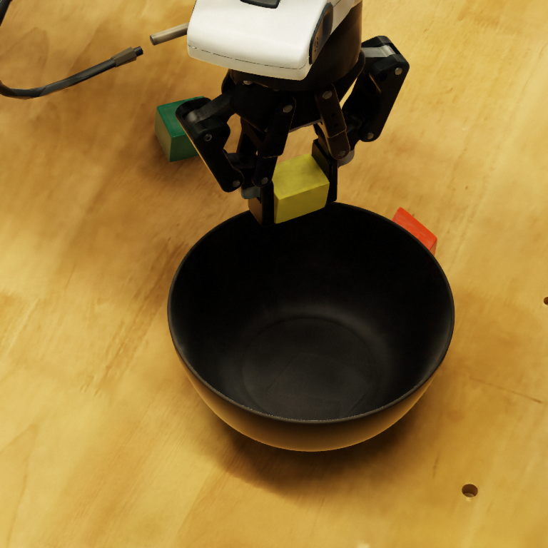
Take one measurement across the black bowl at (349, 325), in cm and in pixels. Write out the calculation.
Real size ~ 17.0 cm
Opposite edges: (172, 341), (454, 314)
Apparent size = sqrt((454 - 172)**2 + (341 - 314)**2) = 283 px
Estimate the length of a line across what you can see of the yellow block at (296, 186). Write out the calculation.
Real size ~ 3.4 cm
Opposite edges: (287, 159), (305, 213)
Apparent size = sqrt((305 - 287)**2 + (213 - 159)**2) = 57 px
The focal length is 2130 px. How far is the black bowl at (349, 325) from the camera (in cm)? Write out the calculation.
Depth = focal length * real size / apparent size = 2130 * 17.0 / 283 = 128.0 cm
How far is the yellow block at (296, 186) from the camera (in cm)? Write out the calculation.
Depth = focal length * real size / apparent size = 2130 * 3.4 / 57 = 127.1 cm
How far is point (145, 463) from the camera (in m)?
1.27
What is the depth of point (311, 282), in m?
1.35
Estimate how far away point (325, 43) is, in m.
1.10
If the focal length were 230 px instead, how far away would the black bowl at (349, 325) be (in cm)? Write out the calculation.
Depth = focal length * real size / apparent size = 230 * 17.0 / 283 = 13.8 cm
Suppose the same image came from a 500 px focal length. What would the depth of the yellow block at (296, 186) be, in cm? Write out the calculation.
Depth = focal length * real size / apparent size = 500 * 3.4 / 57 = 29.8 cm
